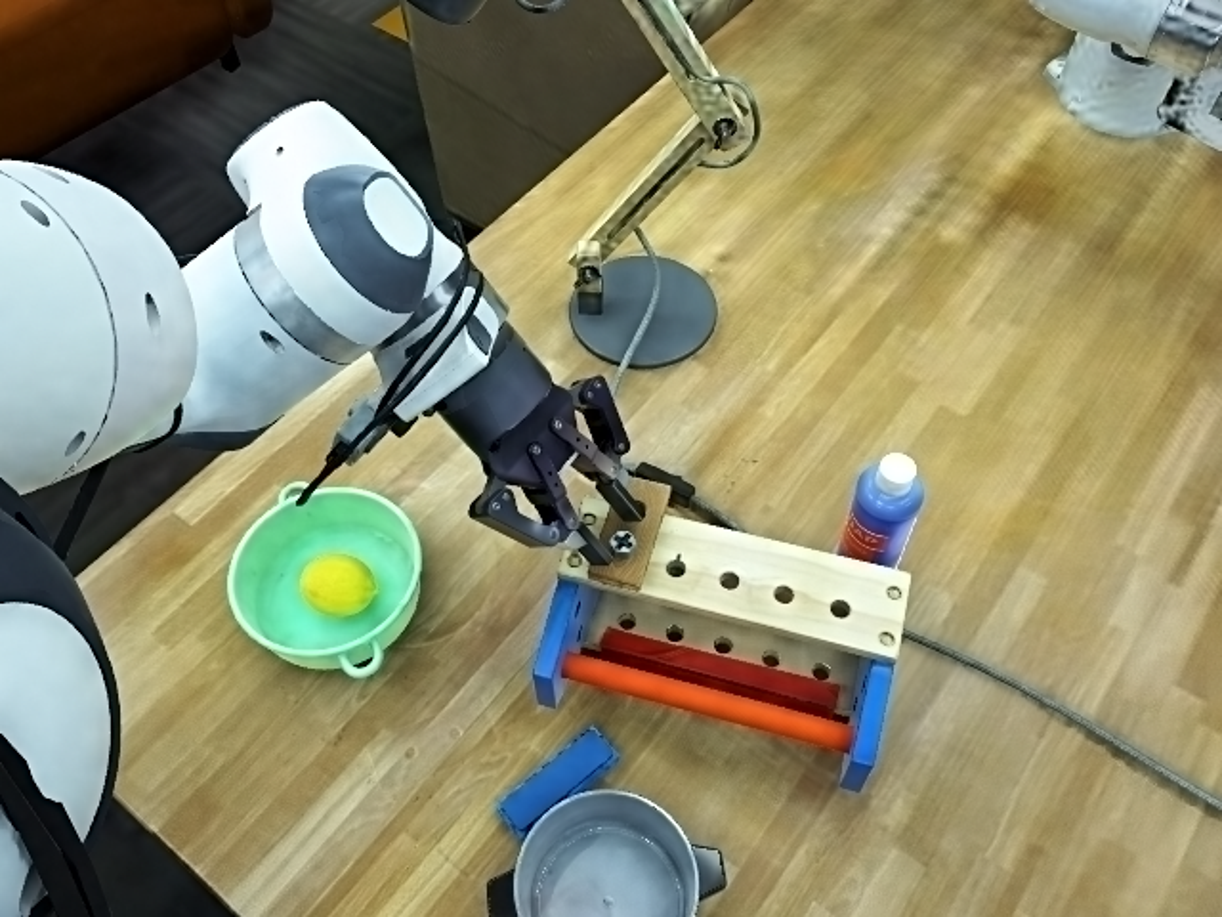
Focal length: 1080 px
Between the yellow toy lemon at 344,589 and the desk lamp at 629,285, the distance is 436 millimetres.
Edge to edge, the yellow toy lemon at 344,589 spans 55 millimetres.
